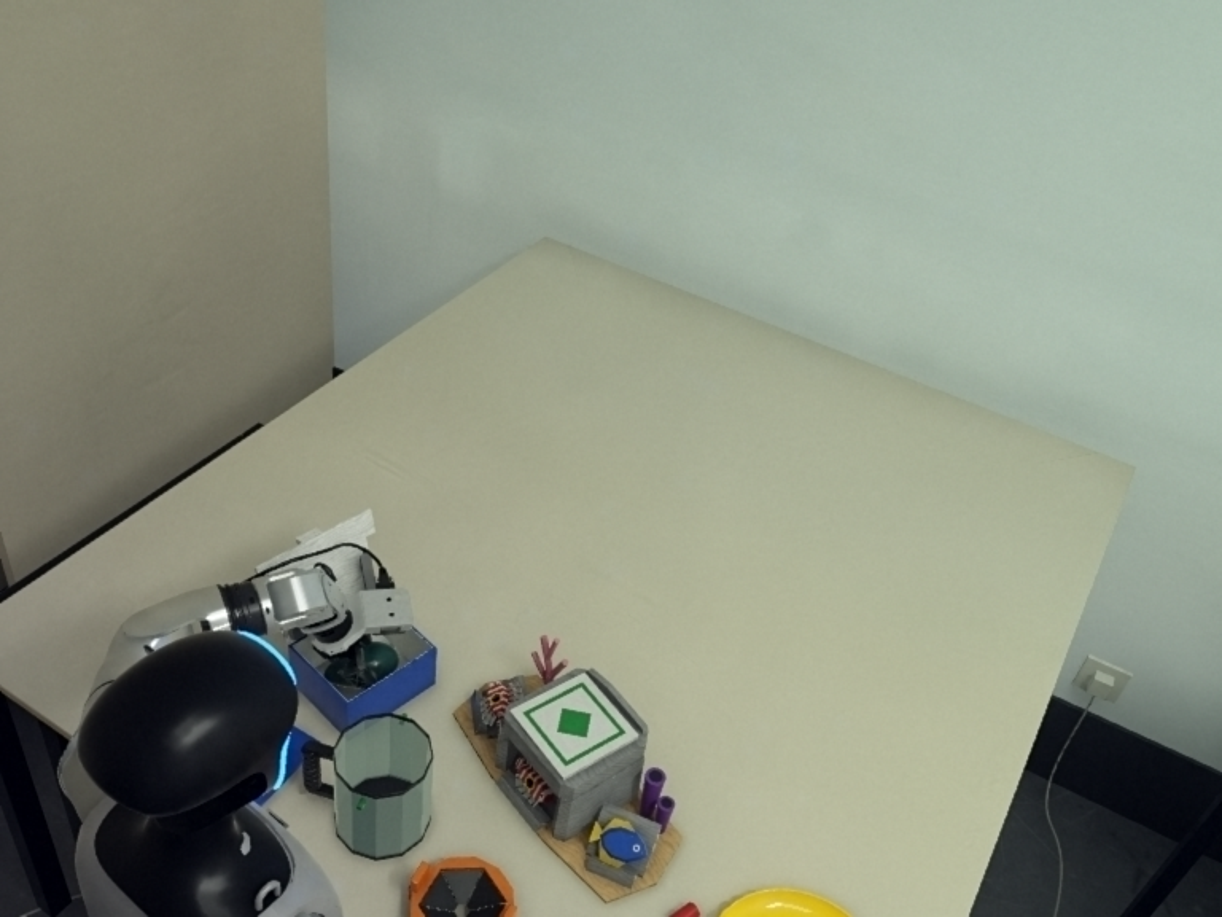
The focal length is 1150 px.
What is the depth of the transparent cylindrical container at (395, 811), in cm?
125.5
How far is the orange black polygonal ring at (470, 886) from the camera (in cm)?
120.7
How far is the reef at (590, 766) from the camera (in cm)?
129.8
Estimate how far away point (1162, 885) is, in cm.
200.5
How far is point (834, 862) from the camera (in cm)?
131.7
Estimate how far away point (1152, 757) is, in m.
2.275
